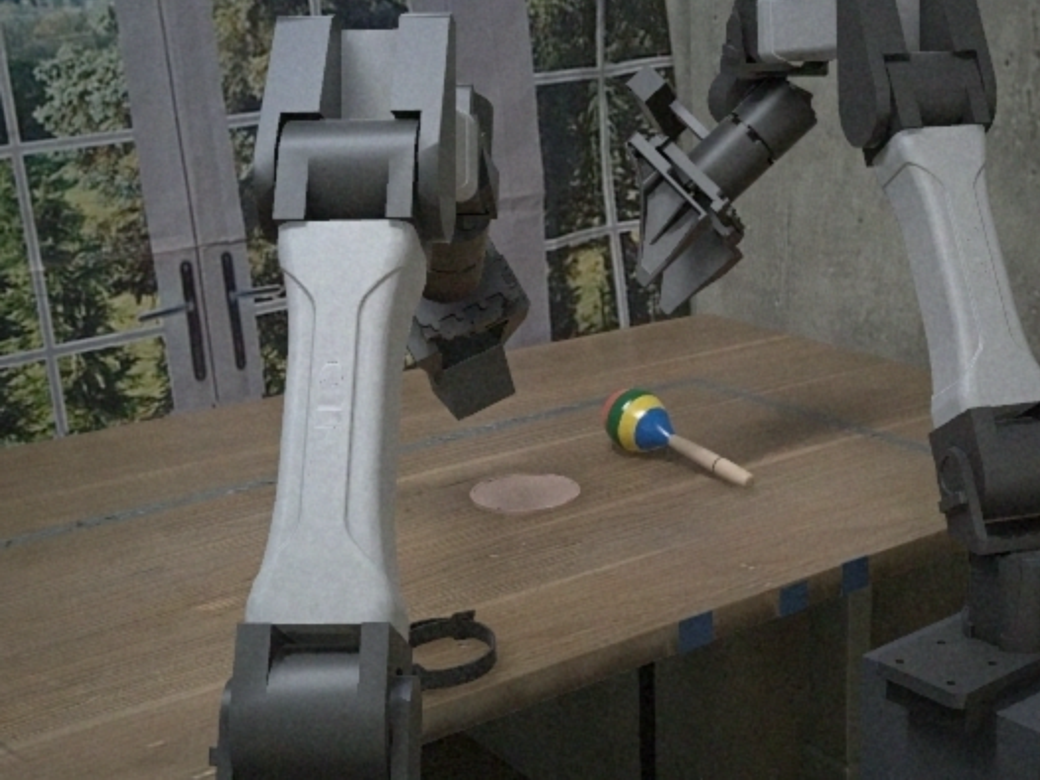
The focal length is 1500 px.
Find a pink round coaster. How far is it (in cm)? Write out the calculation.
Pixel: (527, 488)
Edge pixels: (469, 494), (579, 494)
Size in pixels = 579 − 469 = 110 px
True size ≈ 9.5 cm
Depth = focal length × true size ÷ size in pixels = 1500 × 9.5 ÷ 110 = 129.5 cm
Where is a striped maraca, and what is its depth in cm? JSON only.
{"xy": [644, 425], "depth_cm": 137.3}
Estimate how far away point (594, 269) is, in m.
1.877
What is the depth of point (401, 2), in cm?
163.1
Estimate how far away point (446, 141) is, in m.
0.753
